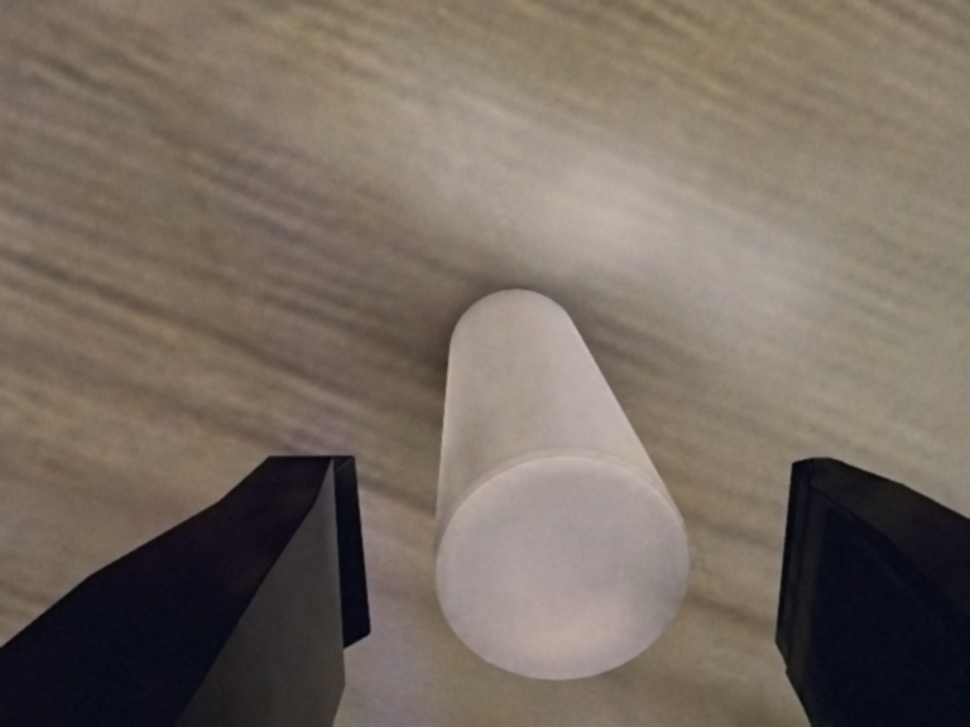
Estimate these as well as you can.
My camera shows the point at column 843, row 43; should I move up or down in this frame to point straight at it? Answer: up
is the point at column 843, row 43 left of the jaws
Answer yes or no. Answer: no
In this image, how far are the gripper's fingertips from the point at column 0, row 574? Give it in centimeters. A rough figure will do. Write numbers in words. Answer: sixteen centimetres
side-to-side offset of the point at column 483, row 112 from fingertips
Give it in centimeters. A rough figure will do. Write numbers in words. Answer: left: one centimetre
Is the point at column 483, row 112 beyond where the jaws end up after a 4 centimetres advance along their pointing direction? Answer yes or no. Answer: yes
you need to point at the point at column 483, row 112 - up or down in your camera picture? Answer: up
